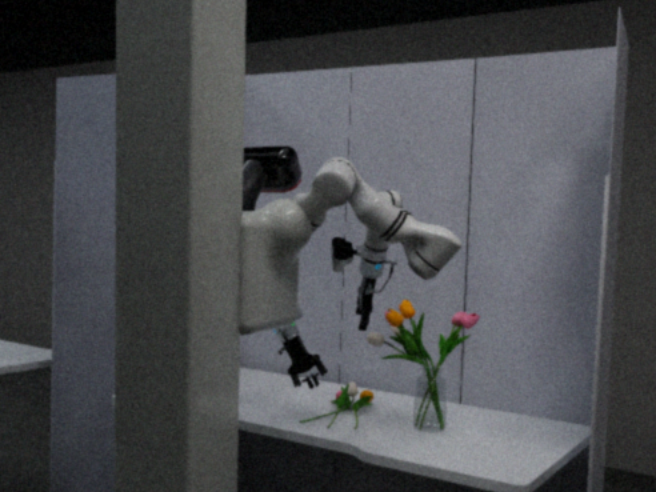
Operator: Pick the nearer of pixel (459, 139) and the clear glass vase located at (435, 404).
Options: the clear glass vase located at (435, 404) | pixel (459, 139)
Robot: the clear glass vase located at (435, 404)
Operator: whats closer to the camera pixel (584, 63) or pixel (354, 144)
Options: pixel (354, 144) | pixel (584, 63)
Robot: pixel (584, 63)
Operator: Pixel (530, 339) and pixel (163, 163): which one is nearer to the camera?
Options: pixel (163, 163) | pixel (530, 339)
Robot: pixel (163, 163)
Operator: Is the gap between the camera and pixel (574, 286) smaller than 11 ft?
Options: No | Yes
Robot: Yes
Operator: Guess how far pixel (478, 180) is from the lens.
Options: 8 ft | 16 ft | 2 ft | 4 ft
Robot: 8 ft
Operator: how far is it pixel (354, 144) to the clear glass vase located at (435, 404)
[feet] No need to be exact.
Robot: 3 ft
